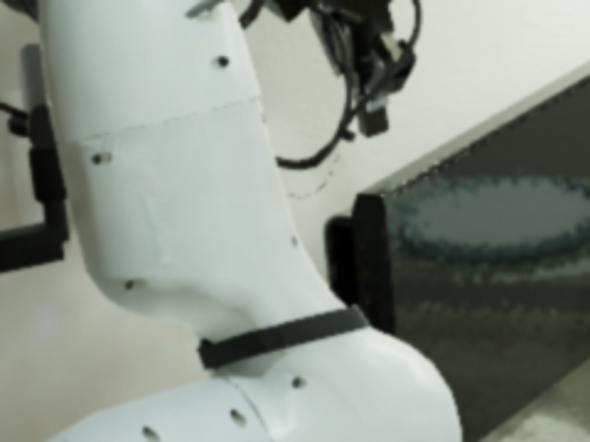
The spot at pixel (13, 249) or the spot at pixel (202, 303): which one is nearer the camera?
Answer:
spot at pixel (202, 303)
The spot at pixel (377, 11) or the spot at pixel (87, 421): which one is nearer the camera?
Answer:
spot at pixel (87, 421)
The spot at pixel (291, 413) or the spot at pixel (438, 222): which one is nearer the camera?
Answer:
spot at pixel (291, 413)
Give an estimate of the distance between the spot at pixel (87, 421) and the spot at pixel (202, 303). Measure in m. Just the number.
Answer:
0.09
